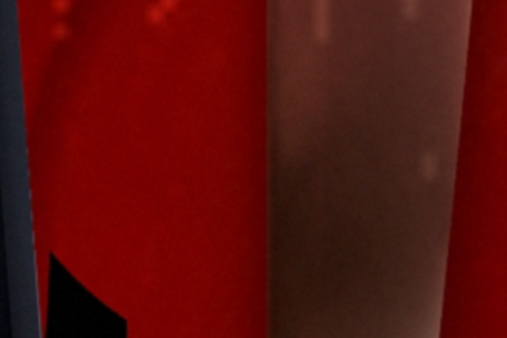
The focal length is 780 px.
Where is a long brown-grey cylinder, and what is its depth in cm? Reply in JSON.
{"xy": [349, 103], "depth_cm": 10.4}
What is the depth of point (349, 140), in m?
0.105
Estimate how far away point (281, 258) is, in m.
0.115
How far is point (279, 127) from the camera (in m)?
0.111
